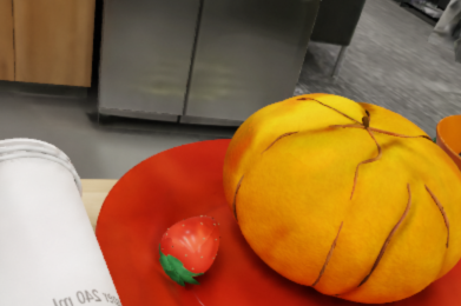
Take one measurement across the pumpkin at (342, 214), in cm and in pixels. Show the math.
True size ≈ 12.1 cm
Edge pixels: (322, 292), (371, 104)
Size in pixels = √((371 − 322)² + (292 − 104)²) = 194 px
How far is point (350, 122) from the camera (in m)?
0.300
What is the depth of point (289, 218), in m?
0.279
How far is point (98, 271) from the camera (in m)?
0.247
